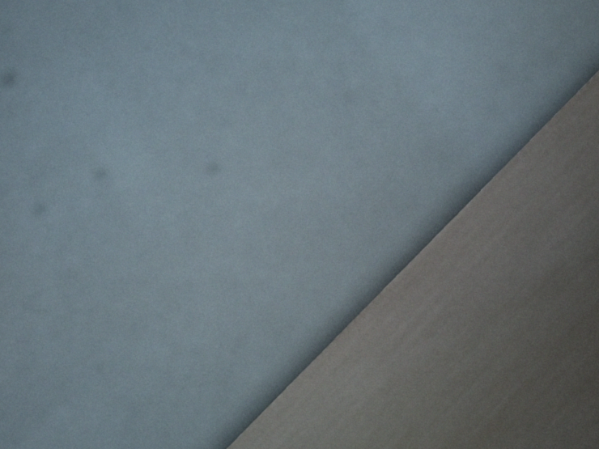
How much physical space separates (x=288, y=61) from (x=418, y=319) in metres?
0.07

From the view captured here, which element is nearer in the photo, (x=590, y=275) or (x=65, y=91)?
(x=590, y=275)

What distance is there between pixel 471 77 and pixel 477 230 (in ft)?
0.14

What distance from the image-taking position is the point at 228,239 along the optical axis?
0.500 ft

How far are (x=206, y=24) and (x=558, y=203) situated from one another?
3.50 inches

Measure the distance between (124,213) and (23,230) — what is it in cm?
2.3

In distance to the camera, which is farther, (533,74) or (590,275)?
(533,74)

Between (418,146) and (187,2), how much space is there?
6.5 cm

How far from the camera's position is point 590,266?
5.05 inches

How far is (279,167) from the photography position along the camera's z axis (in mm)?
155

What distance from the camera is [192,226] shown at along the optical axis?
0.504 feet

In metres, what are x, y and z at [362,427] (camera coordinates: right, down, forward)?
(0.011, 0.037, 0.126)

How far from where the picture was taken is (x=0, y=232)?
0.16m

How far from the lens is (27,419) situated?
148 mm

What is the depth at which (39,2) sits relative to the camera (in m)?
0.17

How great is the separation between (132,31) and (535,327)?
4.39 inches

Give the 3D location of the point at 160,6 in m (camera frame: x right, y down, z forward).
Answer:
(-0.033, -0.052, 0.165)

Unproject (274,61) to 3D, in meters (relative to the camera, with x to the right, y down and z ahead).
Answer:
(-0.006, -0.038, 0.160)

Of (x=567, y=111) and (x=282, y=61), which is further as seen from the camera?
(x=282, y=61)

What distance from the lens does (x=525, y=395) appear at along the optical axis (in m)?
0.12

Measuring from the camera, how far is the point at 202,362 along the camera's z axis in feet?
0.48
